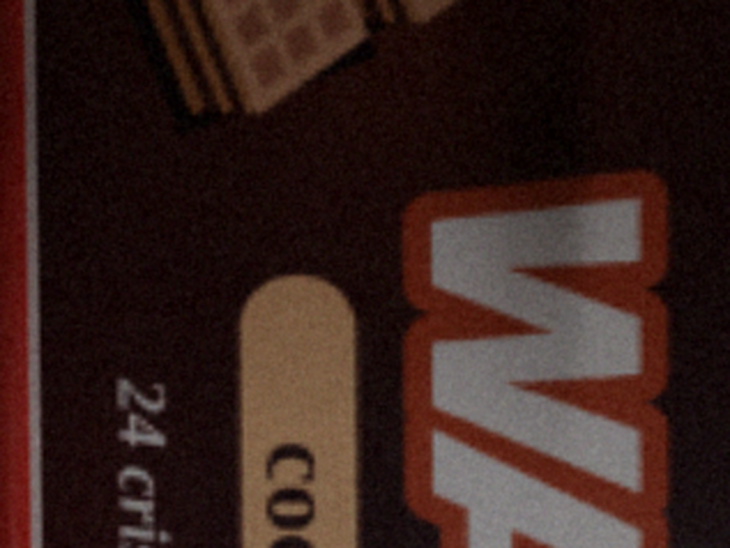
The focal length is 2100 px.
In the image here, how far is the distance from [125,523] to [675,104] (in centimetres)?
6.6

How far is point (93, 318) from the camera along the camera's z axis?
0.660 ft

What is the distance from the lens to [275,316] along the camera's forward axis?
0.202m

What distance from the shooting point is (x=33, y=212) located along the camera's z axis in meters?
0.201

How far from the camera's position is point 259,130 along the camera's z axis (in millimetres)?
202

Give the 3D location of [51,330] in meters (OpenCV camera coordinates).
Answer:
(-0.030, 0.005, 0.201)

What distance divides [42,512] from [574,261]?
0.056 metres

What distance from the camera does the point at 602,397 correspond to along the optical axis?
20.3cm

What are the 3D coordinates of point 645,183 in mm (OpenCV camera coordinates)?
(27, -9, 204)

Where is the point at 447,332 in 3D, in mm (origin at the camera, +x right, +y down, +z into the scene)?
(8, 6, 203)

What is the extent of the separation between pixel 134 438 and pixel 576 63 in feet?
0.181

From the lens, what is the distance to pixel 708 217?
0.670 ft

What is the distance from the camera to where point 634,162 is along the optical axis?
204mm

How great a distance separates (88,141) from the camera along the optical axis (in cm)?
20.1

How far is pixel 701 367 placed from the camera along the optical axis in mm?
204

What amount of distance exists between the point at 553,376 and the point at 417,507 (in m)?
0.018
